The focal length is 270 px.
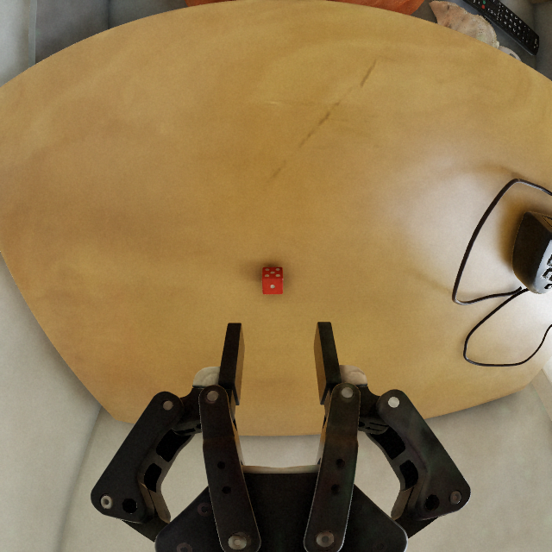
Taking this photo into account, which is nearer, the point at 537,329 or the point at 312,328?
the point at 312,328

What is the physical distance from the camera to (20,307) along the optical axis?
0.257 metres

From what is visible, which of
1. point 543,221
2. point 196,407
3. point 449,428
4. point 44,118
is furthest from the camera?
point 449,428

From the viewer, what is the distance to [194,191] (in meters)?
0.160

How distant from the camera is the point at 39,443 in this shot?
24.0 cm

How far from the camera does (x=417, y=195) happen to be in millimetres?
161

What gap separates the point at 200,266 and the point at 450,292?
21.3 centimetres

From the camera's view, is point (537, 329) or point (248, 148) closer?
point (248, 148)

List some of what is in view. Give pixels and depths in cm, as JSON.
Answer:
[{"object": "small red die", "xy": [275, 287], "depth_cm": 18.5}]

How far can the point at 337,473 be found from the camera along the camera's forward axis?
0.227ft

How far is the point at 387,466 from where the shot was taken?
33.5 cm

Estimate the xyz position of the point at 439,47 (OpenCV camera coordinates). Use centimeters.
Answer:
(9.9, -13.8, 10.2)

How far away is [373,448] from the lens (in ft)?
1.195

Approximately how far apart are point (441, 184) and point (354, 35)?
0.111m

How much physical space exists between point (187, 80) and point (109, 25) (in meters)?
0.335

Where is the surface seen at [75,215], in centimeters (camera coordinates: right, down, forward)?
(-15.2, -4.6, 16.4)

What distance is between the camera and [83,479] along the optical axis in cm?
29.7

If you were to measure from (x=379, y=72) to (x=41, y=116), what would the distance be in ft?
0.735
